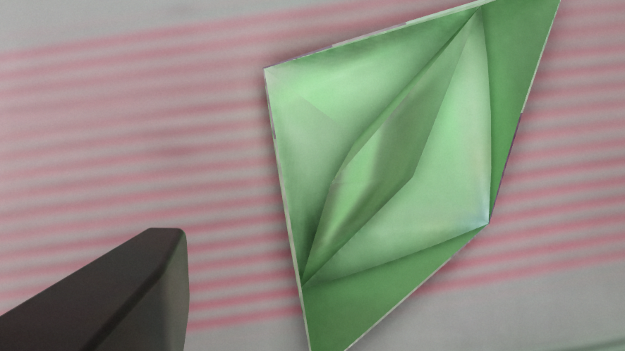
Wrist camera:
In this image, the depth of the spot at pixel (168,67) is roughly 171 mm.
From the lens, the spot at pixel (539,153) is about 178 mm away.
The image puts the green paper boat @ (427,110) at a depth of 168 mm.
